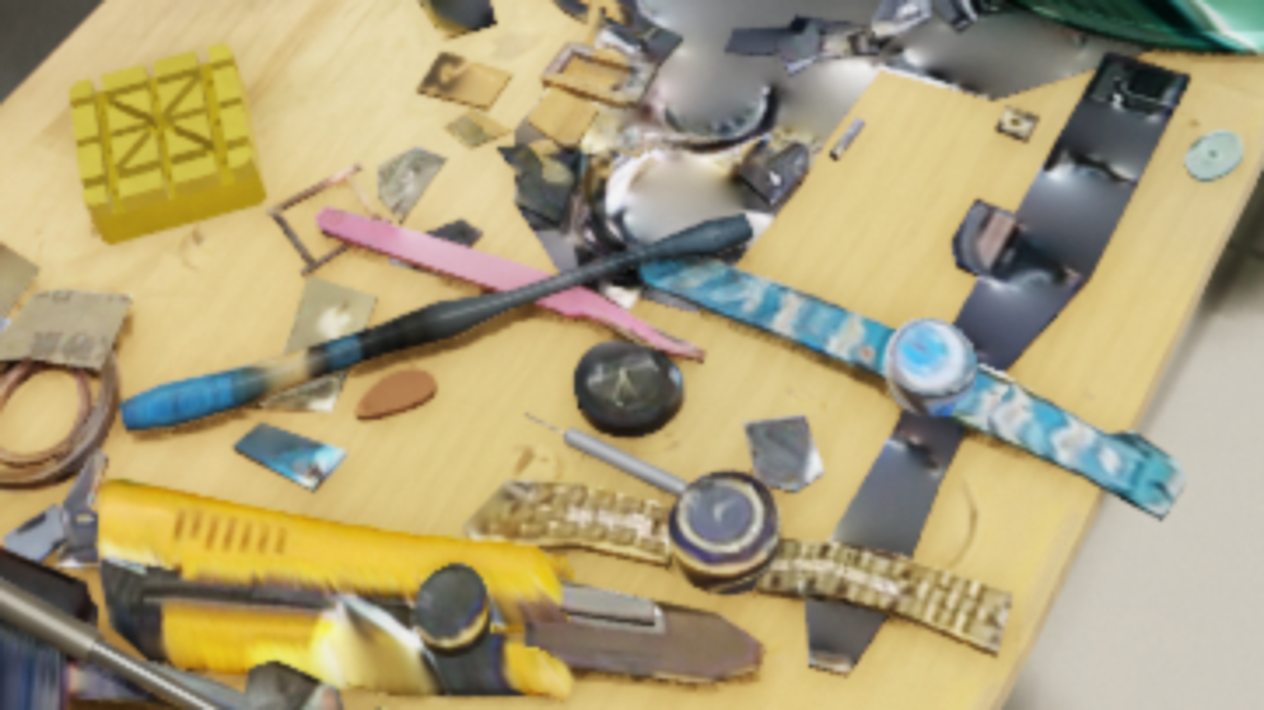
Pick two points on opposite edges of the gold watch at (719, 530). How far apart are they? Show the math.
Physical span ~ 15.6 cm
Edge pixels: (504, 481), (1011, 598)
Span in pixels = sqrt((1011 - 504)**2 + (598 - 481)**2) = 520 px
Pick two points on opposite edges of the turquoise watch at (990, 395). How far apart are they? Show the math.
Physical span ~ 16.8 cm
Edge pixels: (700, 258), (1182, 487)
Span in pixels = sqrt((1182 - 700)**2 + (487 - 258)**2) = 534 px
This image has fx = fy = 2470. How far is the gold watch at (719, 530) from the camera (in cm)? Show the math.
Depth = focal length * physical span / span in pixels = 2470 * 15.6 / 520 = 74.1 cm
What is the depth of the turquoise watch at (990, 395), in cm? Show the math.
Depth = focal length * physical span / span in pixels = 2470 * 16.8 / 534 = 77.7 cm
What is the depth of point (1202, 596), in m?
0.98
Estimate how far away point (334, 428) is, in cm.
77.9
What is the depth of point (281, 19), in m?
0.90
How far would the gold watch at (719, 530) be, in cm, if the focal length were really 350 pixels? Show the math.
Depth = focal length * physical span / span in pixels = 350 * 15.6 / 520 = 10.5 cm
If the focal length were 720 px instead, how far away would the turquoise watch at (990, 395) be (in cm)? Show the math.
Depth = focal length * physical span / span in pixels = 720 * 16.8 / 534 = 22.7 cm
